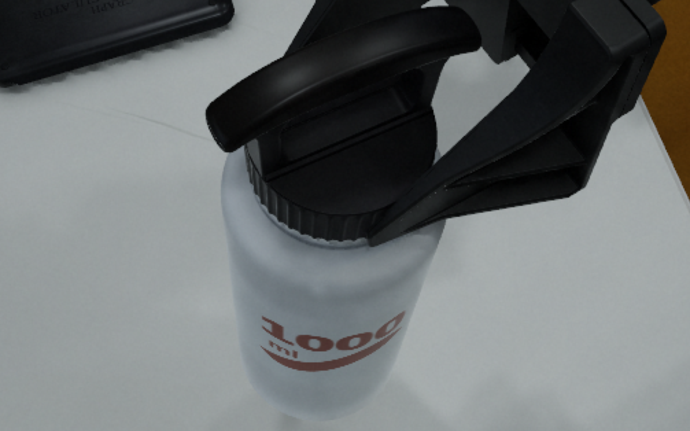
The 3D distance between the black calculator cover at [136, 8] and the spot at [435, 273] comes to 30.5 centimetres.
The 3D distance between the spot at [78, 214] and the black bottle lid at [335, 110] comes to 40.4 centimetres.
The 3D distance between the spot at [47, 286] and the spot at [620, 100] comes to 49.2 centimetres.
The 3D distance between the spot at [13, 412] and the spot at [247, 395] comes to 15.9 centimetres.
The range from the camera to the black calculator cover at [136, 8] is 73.2 centimetres.
The black bottle lid at [335, 110] is at a depth of 33.9 centimetres.
The estimated depth of the spot at [13, 412] from the camera is 64.2 centimetres.
The spot at [151, 262] lies at roughly 67.7 centimetres from the camera.
